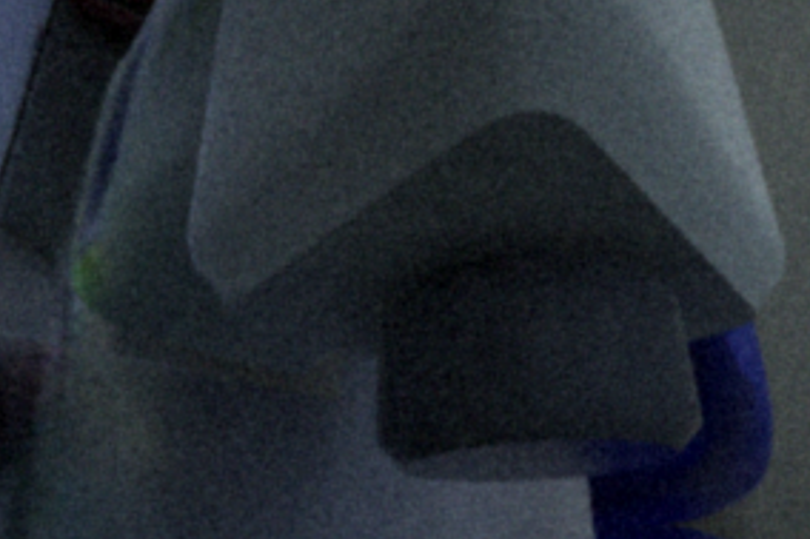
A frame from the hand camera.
I need to line up with the spot at pixel (300, 238). How far sideways (m)?
=> 0.033 m left, approximately.
I need to line up with the spot at pixel (762, 243). How far sideways (m)?
=> 0.078 m right, approximately.
Depth to the spot at pixel (300, 238), please. I need it in m.
=> 0.115 m or so.
If we only count the gripper's forward direction, how far is the spot at pixel (762, 243) from the fingertips (m)?
=> The spot at pixel (762, 243) is 0.044 m ahead.
